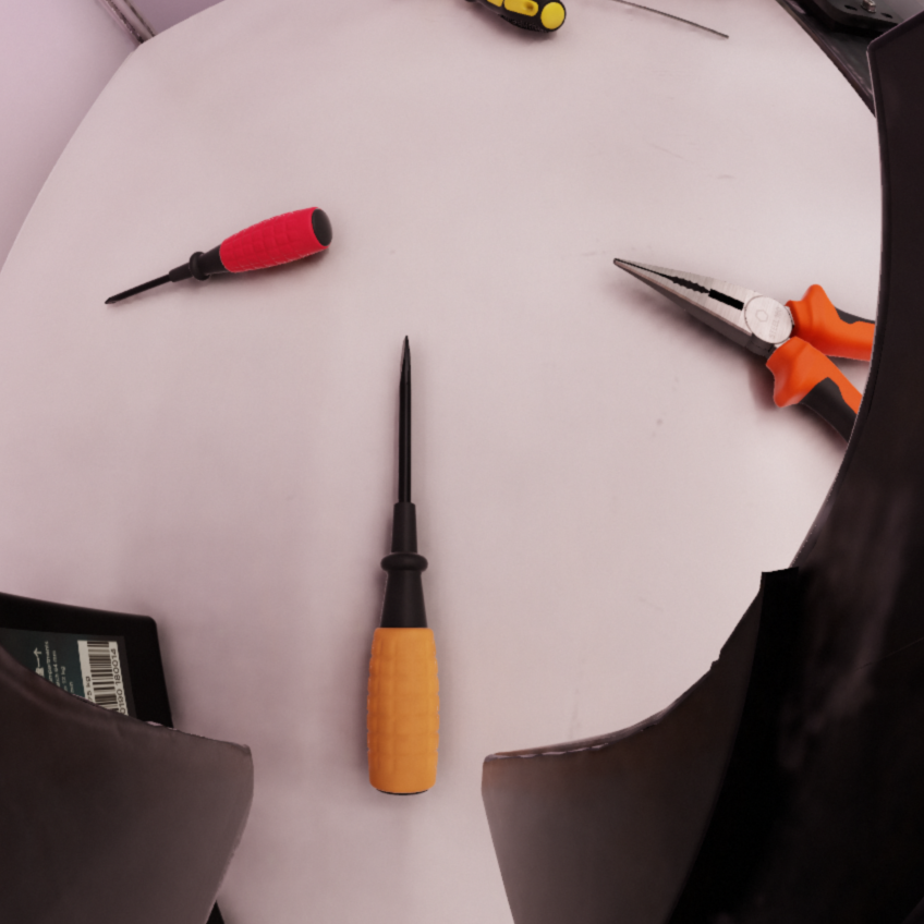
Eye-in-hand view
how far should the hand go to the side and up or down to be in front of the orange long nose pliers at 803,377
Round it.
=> right 14 centimetres, up 7 centimetres
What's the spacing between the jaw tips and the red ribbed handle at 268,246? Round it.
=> approx. 20 centimetres
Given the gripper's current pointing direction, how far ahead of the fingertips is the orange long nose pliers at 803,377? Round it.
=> approx. 5 centimetres
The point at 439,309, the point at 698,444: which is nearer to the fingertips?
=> the point at 698,444
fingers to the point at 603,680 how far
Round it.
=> approx. 9 centimetres
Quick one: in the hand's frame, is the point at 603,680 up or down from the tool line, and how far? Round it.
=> down 2 centimetres
